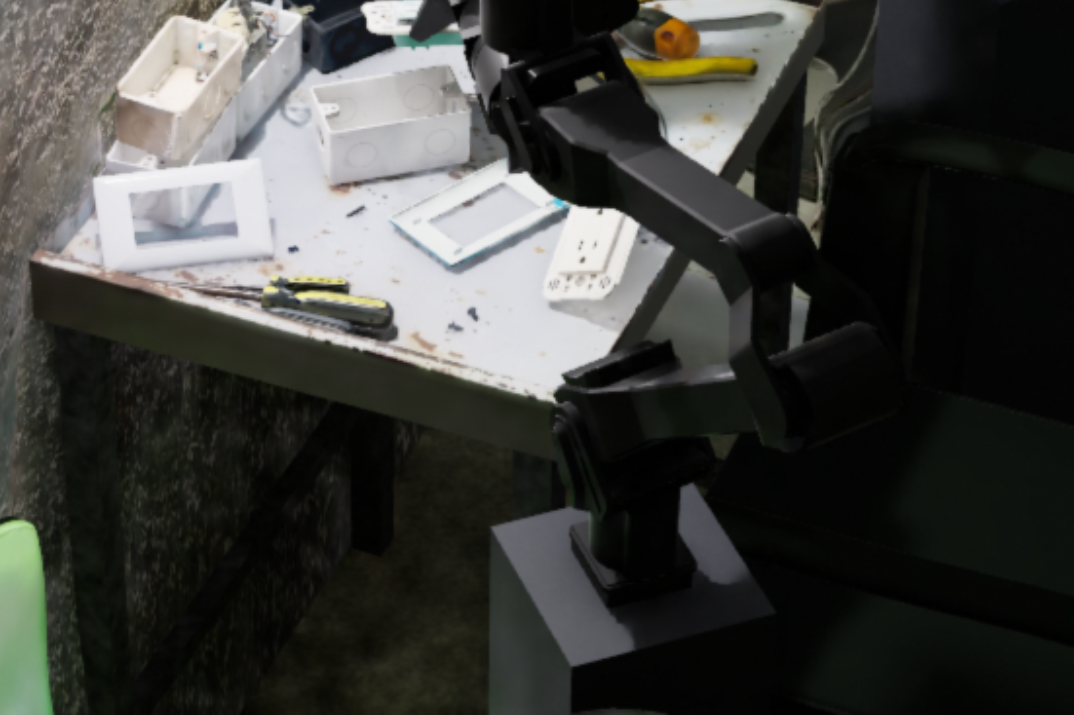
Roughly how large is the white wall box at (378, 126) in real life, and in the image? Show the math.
True size ≈ 11.8 cm
Edges: (312, 137), (469, 111)
Apparent size = √((469 − 312)² + (137 − 111)²) = 159 px
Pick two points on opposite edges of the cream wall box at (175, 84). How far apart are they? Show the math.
True size ≈ 7.0 cm
Edges: (140, 56), (216, 117)
Apparent size = √((216 − 140)² + (117 − 56)²) = 97 px
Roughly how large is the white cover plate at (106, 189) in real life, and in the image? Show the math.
True size ≈ 11.9 cm
Edges: (97, 227), (266, 207)
Apparent size = √((266 − 97)² + (227 − 207)²) = 170 px
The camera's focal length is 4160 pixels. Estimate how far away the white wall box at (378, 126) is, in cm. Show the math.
Depth = focal length × true size ÷ apparent size = 4160 × 11.8 ÷ 159 = 308.7 cm
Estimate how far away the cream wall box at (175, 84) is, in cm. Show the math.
Depth = focal length × true size ÷ apparent size = 4160 × 7.0 ÷ 97 = 300.2 cm
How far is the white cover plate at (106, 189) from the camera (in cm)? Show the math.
Depth = focal length × true size ÷ apparent size = 4160 × 11.9 ÷ 170 = 291.2 cm
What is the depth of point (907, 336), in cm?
319.3
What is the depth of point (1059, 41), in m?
3.227
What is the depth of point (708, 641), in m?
2.629
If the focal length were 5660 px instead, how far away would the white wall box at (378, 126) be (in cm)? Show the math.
Depth = focal length × true size ÷ apparent size = 5660 × 11.8 ÷ 159 = 420.1 cm
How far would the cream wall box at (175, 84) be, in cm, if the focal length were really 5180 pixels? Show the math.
Depth = focal length × true size ÷ apparent size = 5180 × 7.0 ÷ 97 = 373.8 cm
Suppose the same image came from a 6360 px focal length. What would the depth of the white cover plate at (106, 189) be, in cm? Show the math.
Depth = focal length × true size ÷ apparent size = 6360 × 11.9 ÷ 170 = 445.2 cm
